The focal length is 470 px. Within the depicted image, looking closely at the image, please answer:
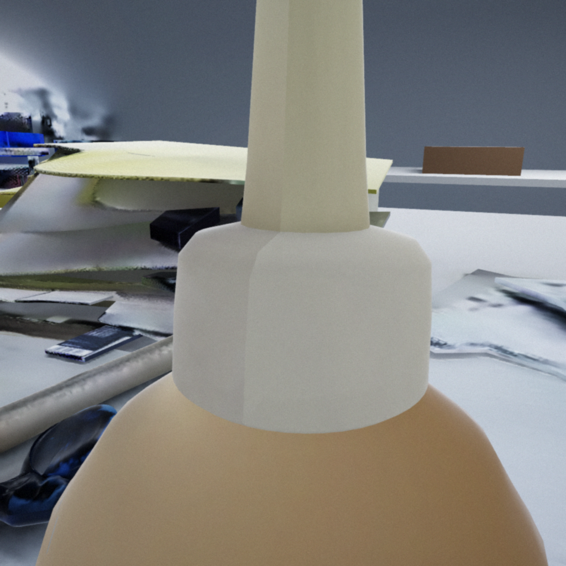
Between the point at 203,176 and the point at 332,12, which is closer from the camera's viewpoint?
the point at 332,12

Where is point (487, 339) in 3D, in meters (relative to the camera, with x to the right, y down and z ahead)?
(0.180, 0.049, 0.415)

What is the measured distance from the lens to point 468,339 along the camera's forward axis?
0.413 meters

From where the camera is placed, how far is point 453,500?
44mm

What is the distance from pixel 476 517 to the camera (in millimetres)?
44

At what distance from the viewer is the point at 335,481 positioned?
0.042m

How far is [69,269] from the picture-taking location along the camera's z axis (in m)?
0.462

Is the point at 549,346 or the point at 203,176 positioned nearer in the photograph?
the point at 549,346

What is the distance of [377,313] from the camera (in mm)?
42

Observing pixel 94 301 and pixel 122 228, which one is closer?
pixel 94 301

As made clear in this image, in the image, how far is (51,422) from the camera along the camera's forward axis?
0.874ft

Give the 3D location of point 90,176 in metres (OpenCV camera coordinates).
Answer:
(-0.191, -0.105, 0.469)

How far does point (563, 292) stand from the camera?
0.475m

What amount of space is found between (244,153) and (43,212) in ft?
0.972

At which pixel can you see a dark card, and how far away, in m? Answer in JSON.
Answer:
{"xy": [104, 342], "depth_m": 0.385}

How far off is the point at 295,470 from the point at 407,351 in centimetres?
1.5

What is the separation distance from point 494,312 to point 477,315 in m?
0.023

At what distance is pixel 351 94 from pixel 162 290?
423 millimetres
